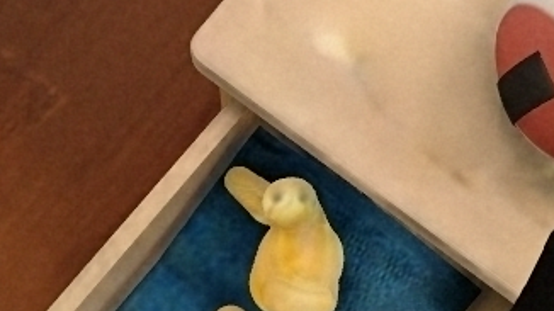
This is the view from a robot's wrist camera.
Question: What's the depth to point (x=296, y=39) in mm?
Answer: 176 millimeters.

Question: Please verify whether the lens is less than 470 millimeters from the yellow duck toy at (x=282, y=281). (Y/N)
Answer: Y.

Question: What distance is there between point (x=480, y=192) and the yellow duck toy at (x=282, y=281) in mm?
Answer: 66 millimeters.

